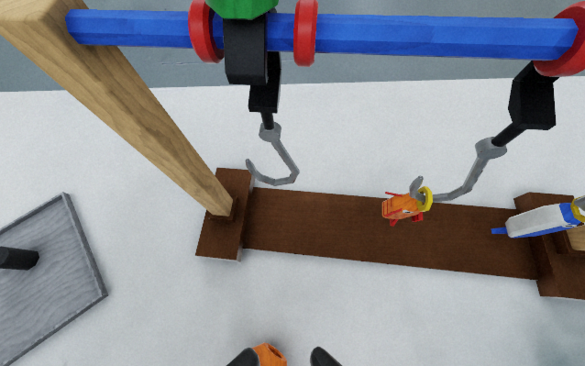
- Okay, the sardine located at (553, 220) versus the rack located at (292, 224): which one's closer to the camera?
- the sardine
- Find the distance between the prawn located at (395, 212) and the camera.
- 0.163 meters
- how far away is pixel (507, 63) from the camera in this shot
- 1.265 meters
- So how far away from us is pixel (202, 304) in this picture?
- 0.214 meters
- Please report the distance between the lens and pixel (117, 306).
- 0.214 meters
